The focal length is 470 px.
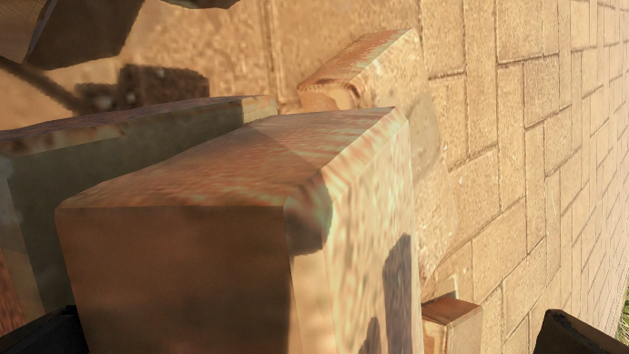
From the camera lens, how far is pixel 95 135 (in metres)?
0.125

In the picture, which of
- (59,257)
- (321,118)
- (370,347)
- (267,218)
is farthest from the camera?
(321,118)

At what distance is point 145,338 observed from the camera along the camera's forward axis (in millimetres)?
85

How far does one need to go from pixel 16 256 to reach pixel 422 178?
0.308 meters

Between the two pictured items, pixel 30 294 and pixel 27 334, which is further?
pixel 30 294

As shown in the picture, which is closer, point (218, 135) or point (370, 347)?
point (370, 347)

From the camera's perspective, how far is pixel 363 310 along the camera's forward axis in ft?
0.308

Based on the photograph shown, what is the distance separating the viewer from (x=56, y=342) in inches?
3.32

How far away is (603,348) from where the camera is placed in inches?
2.92

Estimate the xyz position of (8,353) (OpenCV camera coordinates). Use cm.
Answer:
(-4.8, 2.8, 7.4)

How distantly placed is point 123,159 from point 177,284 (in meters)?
0.064

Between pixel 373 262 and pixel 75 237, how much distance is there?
59 mm

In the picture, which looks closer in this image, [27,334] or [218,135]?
[27,334]

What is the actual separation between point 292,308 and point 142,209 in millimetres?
29

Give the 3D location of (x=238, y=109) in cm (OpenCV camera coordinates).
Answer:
(-2.6, -2.3, 16.1)

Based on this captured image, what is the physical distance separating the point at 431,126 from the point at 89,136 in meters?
0.301

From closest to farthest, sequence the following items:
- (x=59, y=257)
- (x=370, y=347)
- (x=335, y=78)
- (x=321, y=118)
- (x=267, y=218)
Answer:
(x=267, y=218) → (x=370, y=347) → (x=59, y=257) → (x=321, y=118) → (x=335, y=78)

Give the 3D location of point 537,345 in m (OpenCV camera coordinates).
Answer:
(0.044, 0.033, 0.091)

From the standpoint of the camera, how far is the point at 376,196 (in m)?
0.107

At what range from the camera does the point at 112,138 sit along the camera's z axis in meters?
0.127

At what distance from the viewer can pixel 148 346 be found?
0.278 ft

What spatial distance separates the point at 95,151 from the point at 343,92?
0.201 m

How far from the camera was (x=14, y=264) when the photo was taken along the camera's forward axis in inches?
4.46
